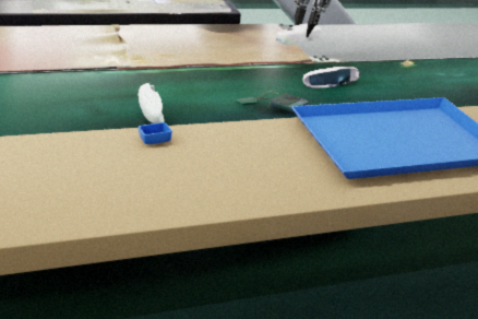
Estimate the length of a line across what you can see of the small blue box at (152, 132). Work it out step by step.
True size ≈ 5.4 cm
Edge pixels: (139, 135), (172, 130)
Size in the image = √((172 - 139)² + (135 - 130)²) = 33 px
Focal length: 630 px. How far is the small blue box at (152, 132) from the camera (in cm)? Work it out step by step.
Distance from the camera = focal length · true size / size in the image = 630 · 5.4 / 33 = 103.1 cm
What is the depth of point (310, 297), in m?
1.809
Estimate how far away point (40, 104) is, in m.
1.179
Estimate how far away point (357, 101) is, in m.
1.335
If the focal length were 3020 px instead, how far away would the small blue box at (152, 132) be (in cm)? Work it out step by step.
Distance from the camera = focal length · true size / size in the image = 3020 · 5.4 / 33 = 494.2 cm
